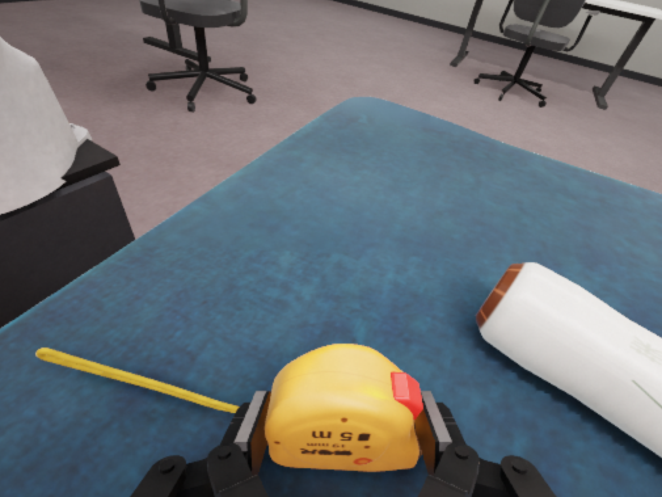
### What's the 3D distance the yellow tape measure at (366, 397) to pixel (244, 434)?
0.051 meters

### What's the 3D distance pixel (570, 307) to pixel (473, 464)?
0.121 meters

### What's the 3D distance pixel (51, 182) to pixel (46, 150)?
0.027 meters

